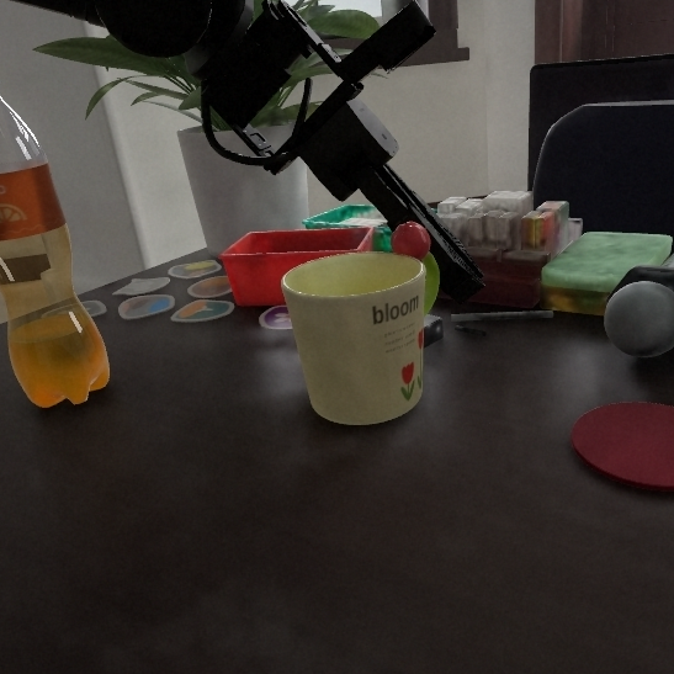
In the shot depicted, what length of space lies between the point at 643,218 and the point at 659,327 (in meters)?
0.61

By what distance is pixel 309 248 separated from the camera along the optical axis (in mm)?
707

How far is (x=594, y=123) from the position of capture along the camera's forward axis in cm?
100.5

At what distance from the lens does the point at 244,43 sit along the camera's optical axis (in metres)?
0.49

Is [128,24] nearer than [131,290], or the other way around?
[128,24]

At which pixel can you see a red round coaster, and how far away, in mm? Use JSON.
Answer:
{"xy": [653, 451], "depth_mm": 348}

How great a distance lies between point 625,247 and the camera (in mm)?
587

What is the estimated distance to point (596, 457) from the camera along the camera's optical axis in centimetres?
35.0

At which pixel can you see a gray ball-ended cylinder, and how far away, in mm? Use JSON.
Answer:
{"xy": [647, 330], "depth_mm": 425}

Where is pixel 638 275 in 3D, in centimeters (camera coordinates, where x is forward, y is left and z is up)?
(47.1, -23.2, 4.8)

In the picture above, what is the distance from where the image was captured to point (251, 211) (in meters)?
0.79

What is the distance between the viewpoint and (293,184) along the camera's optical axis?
0.81 meters

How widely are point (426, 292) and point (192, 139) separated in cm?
43.3

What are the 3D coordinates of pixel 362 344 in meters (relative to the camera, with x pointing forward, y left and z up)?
(0.390, -0.016, -0.004)

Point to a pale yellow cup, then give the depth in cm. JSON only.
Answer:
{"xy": [353, 343], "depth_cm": 39.0}

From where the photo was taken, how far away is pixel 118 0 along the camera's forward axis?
429 millimetres

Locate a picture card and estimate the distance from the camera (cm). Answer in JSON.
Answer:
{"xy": [202, 311], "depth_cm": 66.2}

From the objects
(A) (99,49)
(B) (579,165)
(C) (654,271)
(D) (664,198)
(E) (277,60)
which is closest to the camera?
(C) (654,271)

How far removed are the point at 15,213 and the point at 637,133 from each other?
88.6 centimetres

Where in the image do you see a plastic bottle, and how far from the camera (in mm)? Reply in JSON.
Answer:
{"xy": [54, 367], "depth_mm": 477}

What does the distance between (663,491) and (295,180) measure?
23.73 inches

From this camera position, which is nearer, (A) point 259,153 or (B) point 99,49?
(A) point 259,153
